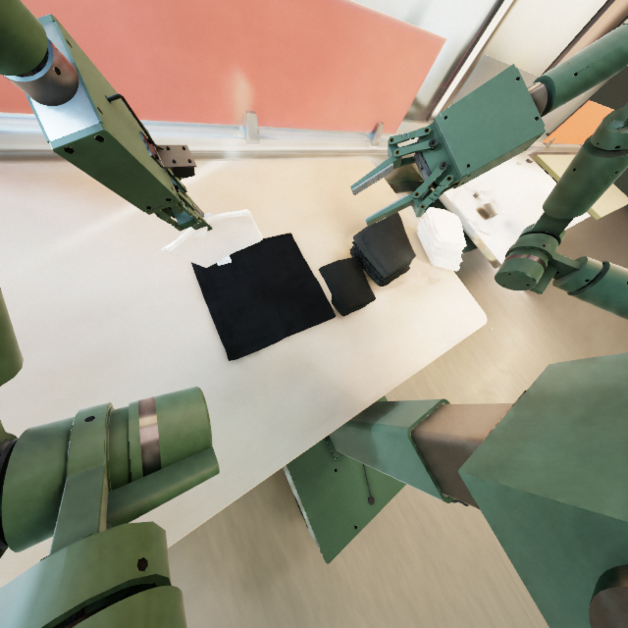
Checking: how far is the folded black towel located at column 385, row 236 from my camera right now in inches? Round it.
approximately 27 inches
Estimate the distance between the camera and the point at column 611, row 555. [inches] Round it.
approximately 6 inches
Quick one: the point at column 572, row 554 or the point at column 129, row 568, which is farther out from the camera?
the point at column 572, row 554
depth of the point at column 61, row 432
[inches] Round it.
approximately 5 inches
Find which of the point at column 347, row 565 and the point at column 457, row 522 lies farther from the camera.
the point at column 457, row 522
